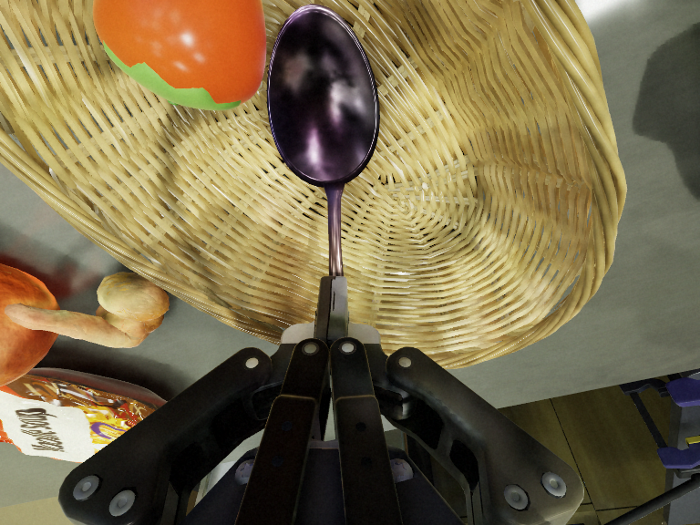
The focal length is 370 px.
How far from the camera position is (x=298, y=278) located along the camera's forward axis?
189mm

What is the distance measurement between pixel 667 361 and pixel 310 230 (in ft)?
1.034

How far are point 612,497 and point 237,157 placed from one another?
1.886 metres

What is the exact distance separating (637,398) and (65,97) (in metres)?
0.847

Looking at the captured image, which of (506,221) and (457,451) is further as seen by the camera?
(506,221)

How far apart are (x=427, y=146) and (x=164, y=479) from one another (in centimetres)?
14.6

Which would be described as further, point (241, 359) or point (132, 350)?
point (132, 350)

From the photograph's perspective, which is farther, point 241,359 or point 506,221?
point 506,221

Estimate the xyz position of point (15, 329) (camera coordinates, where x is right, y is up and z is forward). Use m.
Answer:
(-0.178, -0.036, 0.195)

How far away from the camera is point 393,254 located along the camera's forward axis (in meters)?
0.205

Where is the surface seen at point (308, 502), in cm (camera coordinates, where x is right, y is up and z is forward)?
(-1.0, -5.6, 8.5)

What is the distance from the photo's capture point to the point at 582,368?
30.7 cm

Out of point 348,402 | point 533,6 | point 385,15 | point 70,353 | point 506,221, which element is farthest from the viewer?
point 70,353

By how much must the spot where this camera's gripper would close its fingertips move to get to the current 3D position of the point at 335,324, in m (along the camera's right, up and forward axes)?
(0.002, -0.008, -0.032)

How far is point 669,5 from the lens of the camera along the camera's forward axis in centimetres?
13.0

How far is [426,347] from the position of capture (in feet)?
0.650

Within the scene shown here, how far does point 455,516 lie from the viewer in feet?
0.280

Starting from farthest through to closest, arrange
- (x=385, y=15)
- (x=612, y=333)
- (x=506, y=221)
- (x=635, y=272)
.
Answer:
(x=612, y=333) → (x=635, y=272) → (x=506, y=221) → (x=385, y=15)

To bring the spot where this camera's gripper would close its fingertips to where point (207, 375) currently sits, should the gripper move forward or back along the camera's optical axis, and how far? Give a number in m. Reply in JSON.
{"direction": "back", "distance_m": 0.053}

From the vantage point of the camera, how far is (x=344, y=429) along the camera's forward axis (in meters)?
0.094

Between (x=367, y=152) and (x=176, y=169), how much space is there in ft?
0.261

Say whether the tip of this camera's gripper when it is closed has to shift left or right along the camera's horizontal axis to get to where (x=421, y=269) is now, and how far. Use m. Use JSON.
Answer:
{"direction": "right", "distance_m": 0.047}

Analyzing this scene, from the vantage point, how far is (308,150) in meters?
0.153

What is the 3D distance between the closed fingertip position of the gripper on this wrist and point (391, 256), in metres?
0.054

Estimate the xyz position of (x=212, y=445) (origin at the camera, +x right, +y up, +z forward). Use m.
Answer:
(-0.041, -0.055, 0.110)

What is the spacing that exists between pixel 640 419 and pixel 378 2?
1.978 metres

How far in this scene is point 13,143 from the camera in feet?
0.356
